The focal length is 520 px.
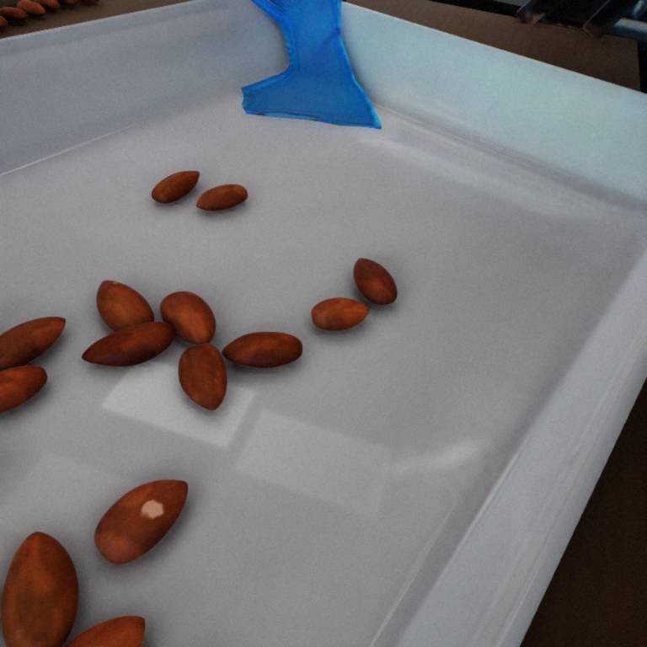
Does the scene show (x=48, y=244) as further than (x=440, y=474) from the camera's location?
Yes

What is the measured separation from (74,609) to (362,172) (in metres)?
0.188

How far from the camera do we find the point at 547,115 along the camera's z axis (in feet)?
0.761

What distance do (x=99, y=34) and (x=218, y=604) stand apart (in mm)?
230

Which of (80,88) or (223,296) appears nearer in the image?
(223,296)

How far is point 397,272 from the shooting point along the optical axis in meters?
0.179

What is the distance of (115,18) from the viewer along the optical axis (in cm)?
22.7

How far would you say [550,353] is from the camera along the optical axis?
157 mm

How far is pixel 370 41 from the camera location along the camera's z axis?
0.885ft

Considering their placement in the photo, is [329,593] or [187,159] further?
[187,159]

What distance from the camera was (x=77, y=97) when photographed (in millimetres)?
221

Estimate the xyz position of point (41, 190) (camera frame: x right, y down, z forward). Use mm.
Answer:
(-108, -51, 198)

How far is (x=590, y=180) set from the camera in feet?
0.754

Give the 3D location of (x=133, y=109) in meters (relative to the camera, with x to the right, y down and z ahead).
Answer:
(-0.088, -0.099, 0.239)

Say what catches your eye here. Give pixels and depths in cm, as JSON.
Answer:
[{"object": "brown almond", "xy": [382, 286], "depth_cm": 16.2}]

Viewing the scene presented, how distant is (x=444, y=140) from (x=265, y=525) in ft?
0.682

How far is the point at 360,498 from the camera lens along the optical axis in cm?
12.0

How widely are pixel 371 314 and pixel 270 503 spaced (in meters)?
0.069
